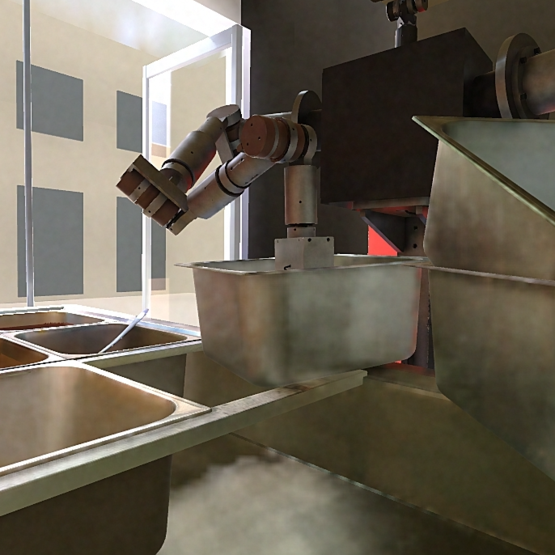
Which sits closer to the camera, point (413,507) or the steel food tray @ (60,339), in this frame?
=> Point (413,507)
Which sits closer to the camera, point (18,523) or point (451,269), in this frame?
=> Point (18,523)
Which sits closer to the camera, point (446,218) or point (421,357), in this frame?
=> Point (446,218)
